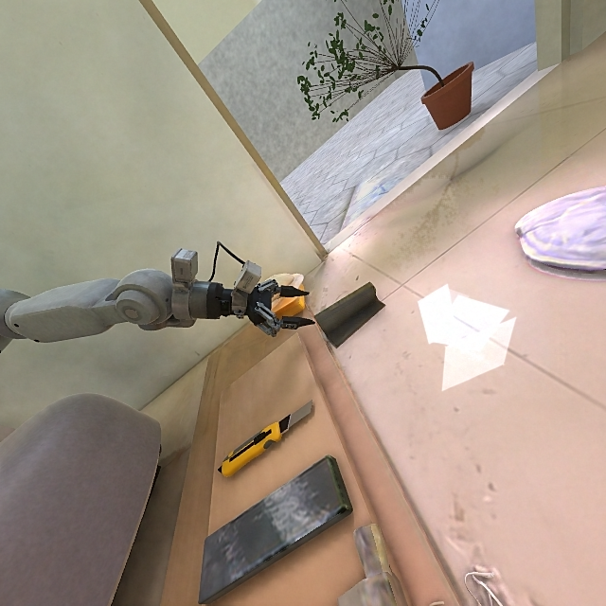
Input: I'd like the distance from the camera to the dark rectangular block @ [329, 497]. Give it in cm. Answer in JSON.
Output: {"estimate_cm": 25.5}
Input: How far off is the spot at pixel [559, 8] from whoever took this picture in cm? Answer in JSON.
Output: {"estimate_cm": 64.2}
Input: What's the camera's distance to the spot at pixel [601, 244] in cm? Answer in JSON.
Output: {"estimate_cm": 28.2}
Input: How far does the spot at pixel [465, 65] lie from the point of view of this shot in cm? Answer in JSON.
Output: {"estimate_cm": 88.1}
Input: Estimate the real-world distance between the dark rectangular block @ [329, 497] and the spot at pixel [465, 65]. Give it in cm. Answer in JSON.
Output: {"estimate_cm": 145.2}
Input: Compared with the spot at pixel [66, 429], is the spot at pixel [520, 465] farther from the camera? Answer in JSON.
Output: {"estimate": false}
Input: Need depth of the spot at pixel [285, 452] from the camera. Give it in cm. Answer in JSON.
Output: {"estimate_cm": 34.8}
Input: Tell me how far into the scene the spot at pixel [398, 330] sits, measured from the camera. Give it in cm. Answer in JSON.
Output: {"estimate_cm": 40.9}
